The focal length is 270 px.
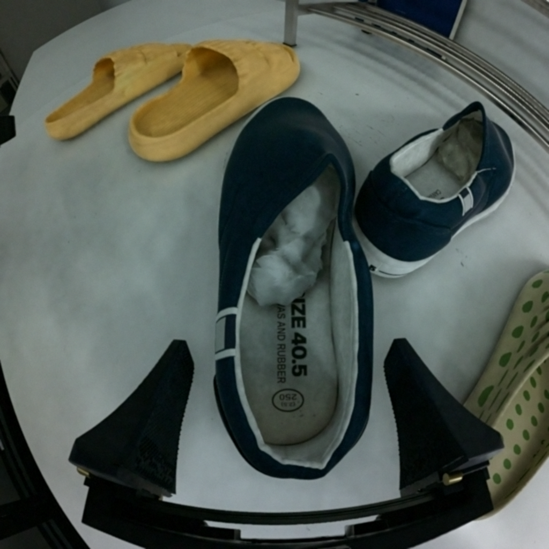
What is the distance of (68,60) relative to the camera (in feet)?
1.403

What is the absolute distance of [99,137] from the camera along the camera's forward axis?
0.249 metres

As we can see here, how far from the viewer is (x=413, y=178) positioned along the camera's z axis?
18.9 cm

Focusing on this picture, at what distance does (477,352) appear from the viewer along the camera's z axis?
156 millimetres

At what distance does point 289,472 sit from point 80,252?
224 mm

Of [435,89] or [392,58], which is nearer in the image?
[435,89]

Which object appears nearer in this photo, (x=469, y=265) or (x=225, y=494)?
(x=225, y=494)

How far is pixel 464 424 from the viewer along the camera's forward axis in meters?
0.069

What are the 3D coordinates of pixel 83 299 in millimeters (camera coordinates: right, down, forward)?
(-149, 20, 174)

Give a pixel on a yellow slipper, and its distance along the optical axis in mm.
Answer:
[221, 68], 264 mm

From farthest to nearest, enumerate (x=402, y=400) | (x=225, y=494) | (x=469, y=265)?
1. (x=469, y=265)
2. (x=225, y=494)
3. (x=402, y=400)

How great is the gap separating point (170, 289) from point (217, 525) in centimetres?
16.5

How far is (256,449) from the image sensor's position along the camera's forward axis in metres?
0.077

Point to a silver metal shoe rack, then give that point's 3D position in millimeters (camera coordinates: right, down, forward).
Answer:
[291, 10], at (26, -388, 263)

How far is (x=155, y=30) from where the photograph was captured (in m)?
0.425

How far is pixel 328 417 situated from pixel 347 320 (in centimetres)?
5.3

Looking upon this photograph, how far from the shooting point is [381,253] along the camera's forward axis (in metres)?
0.155

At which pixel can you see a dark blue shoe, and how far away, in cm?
(312, 420), 12.7 cm

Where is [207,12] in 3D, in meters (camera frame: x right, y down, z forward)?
(-0.181, -0.707, 0.467)

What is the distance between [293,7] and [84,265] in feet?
1.410
